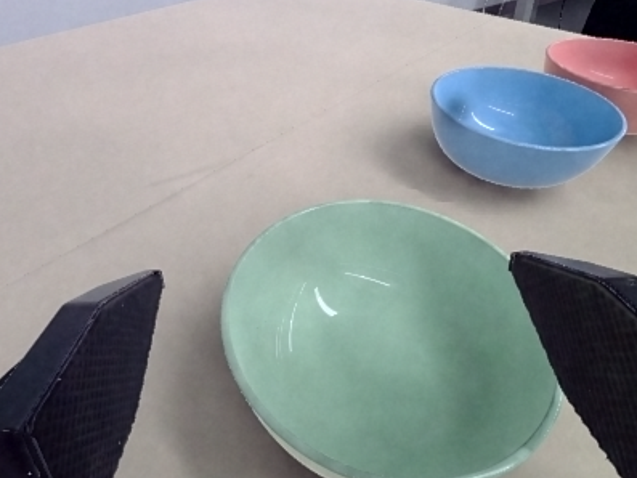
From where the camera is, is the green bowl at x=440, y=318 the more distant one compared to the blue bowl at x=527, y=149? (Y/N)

N

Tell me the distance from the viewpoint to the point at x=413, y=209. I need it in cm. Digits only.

22.8

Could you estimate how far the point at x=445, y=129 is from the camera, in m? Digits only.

0.315

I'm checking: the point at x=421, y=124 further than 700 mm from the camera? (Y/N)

N

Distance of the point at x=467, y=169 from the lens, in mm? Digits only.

325

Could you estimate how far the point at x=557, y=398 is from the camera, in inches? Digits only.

6.3

